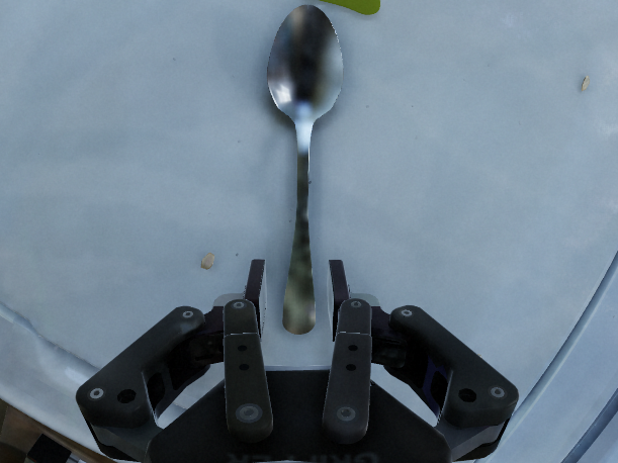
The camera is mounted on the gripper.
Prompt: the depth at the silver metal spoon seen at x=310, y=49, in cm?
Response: Its depth is about 18.3 cm.

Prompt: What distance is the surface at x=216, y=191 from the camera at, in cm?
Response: The depth is 20.8 cm.

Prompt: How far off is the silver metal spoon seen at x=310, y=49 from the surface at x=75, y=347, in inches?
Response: Straight line: 8.8 in.

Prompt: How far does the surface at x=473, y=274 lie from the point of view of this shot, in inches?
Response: It's roughly 9.0 in from the lens.

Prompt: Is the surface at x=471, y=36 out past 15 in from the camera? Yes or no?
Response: No

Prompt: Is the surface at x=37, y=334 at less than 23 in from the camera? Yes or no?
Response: Yes

